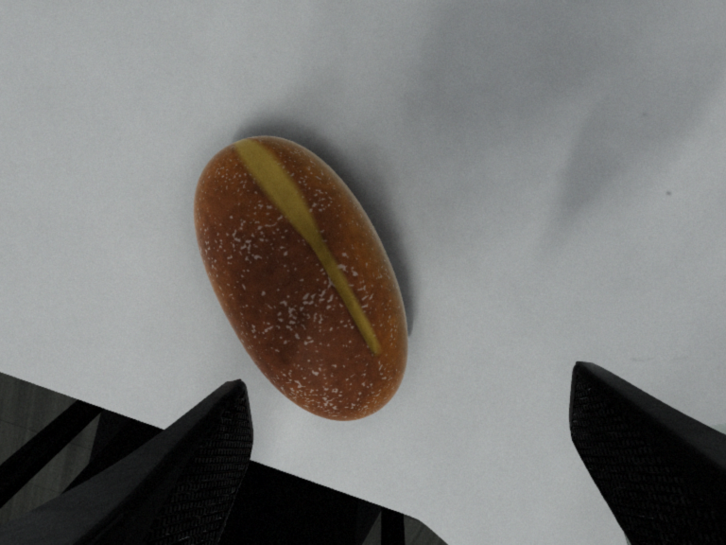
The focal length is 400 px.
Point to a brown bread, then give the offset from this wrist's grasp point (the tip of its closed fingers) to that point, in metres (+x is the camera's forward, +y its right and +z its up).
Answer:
[292, 217], offset (0.016, -0.035, 0.054)

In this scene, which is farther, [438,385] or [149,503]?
[438,385]

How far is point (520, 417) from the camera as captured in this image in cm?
19.9

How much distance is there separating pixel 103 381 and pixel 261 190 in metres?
0.147

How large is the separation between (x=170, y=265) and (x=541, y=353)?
176 mm

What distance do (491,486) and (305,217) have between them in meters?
0.180

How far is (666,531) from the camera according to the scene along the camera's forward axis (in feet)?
0.243

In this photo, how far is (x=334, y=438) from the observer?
0.208 meters

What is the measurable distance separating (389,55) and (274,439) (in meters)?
0.187

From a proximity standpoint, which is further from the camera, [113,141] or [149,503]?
[113,141]

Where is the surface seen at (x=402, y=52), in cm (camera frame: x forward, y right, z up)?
(15.1, 1.5, 8.3)

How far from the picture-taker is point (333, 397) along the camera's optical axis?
144 mm

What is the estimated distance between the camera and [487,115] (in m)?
0.156

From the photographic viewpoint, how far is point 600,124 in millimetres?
155

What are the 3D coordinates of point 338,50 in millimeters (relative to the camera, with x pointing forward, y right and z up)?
(152, -9, 84)

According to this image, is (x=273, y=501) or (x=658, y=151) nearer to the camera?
(x=658, y=151)

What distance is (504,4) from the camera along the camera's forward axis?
0.473ft

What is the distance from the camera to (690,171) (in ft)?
0.519
